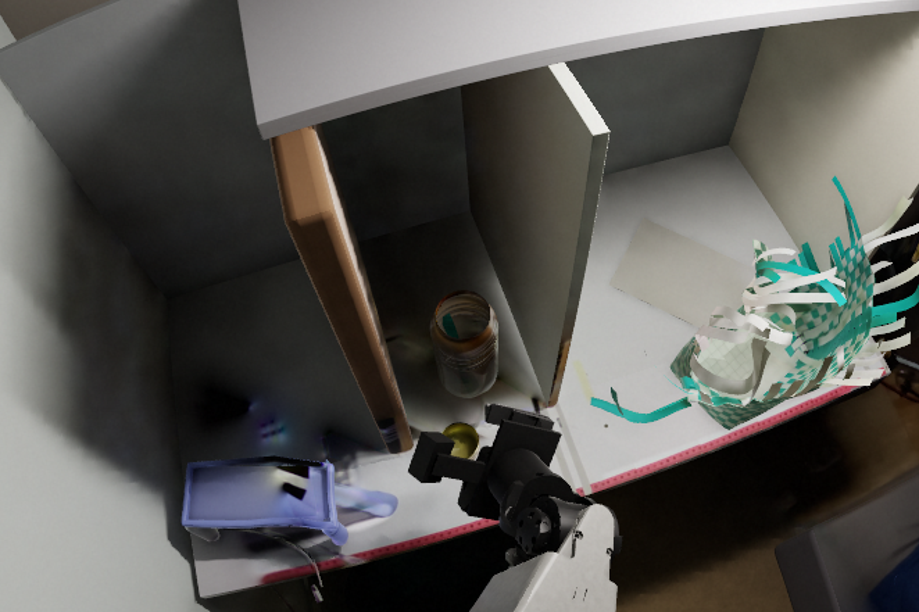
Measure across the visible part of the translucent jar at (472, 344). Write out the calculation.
Real size: about 8.3 cm
Opposite edges: (433, 344), (498, 344)
Size in the image = 498 - 433 = 65 px
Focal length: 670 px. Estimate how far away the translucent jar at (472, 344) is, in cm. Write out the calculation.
Distance from the camera = focal length * real size / size in the image = 670 * 8.3 / 65 = 85.6 cm
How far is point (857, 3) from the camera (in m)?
0.471
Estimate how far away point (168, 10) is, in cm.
64.8
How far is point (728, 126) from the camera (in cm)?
103.0
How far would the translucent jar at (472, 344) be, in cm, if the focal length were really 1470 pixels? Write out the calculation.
Distance from the camera = focal length * real size / size in the image = 1470 * 8.3 / 65 = 187.7 cm
